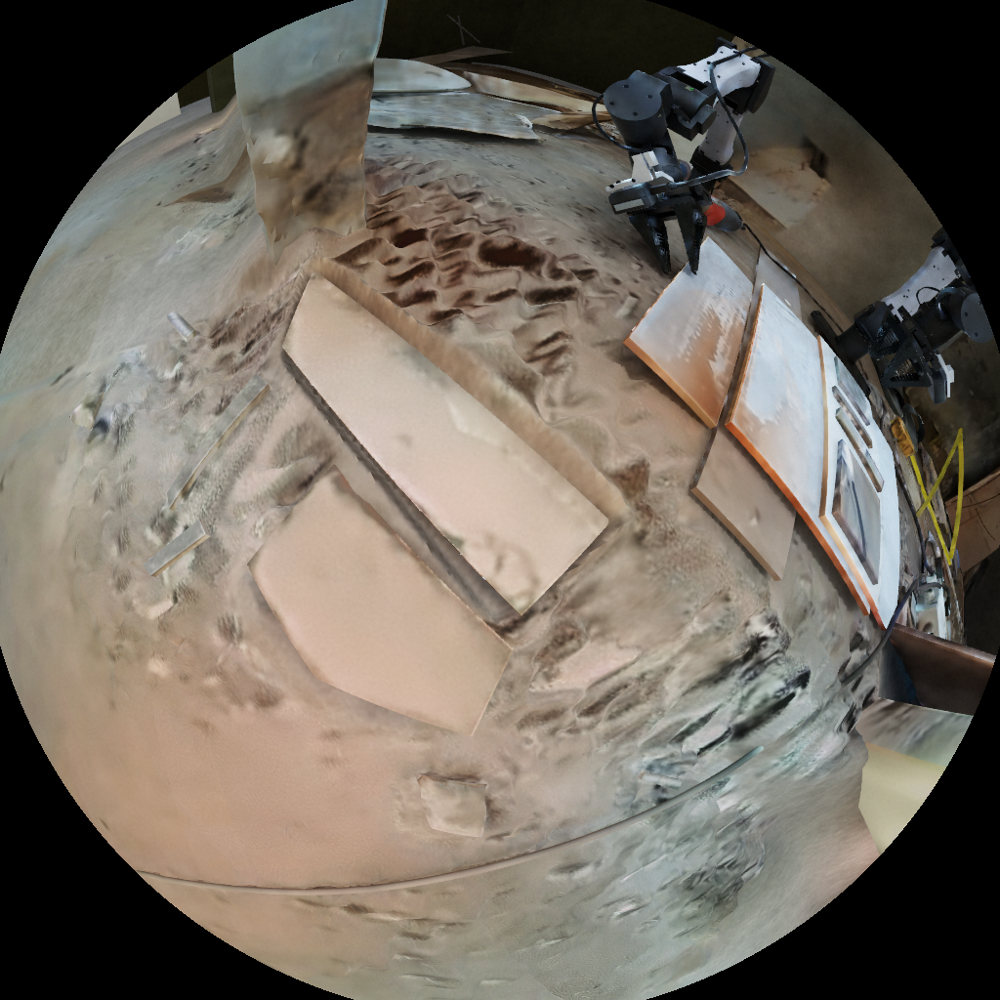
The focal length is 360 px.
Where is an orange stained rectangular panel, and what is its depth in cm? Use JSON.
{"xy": [713, 313], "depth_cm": 30.5}
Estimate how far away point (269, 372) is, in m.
0.256
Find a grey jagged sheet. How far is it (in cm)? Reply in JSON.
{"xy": [452, 106], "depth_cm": 47.7}
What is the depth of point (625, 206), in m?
0.246
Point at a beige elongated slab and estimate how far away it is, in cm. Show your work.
Location: (428, 417)
Opposite edges: (387, 473), (468, 392)
Size in pixels = √((468 - 387)² + (473 - 392)²) = 115 px
True size ≈ 8.2 cm
Depth = focal length · true size / size in pixels = 360 · 8.2 / 115 = 25.7 cm
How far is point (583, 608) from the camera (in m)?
0.270
